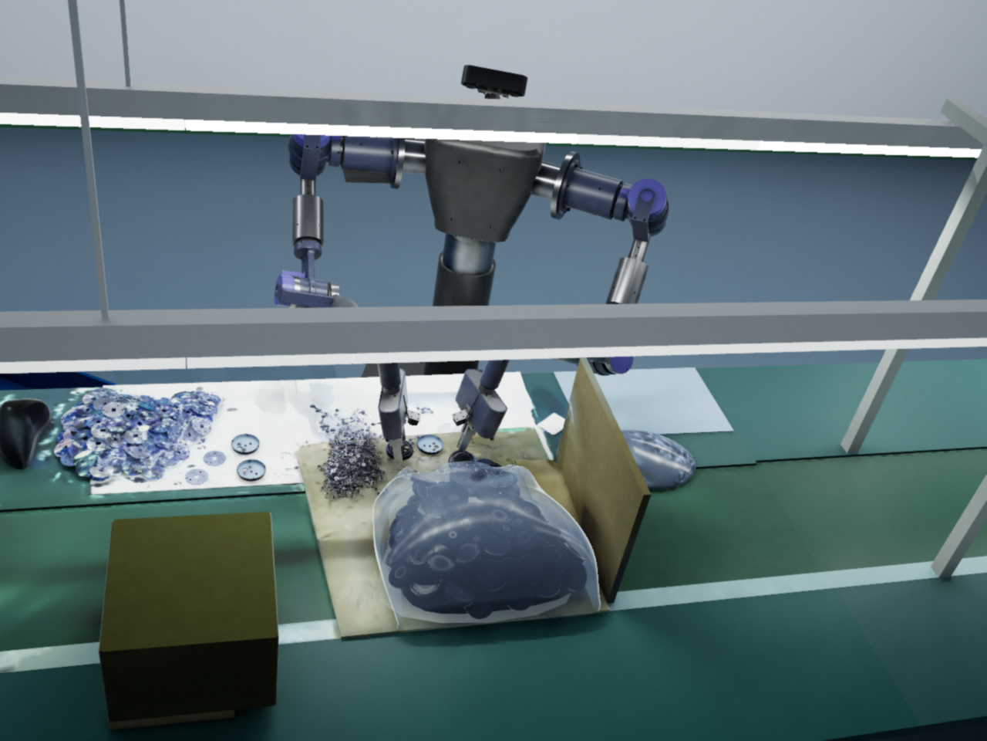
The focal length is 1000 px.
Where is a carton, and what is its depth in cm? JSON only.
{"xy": [186, 647], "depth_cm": 167.4}
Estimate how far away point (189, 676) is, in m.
1.723
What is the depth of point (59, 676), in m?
1.844
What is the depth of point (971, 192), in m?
2.248
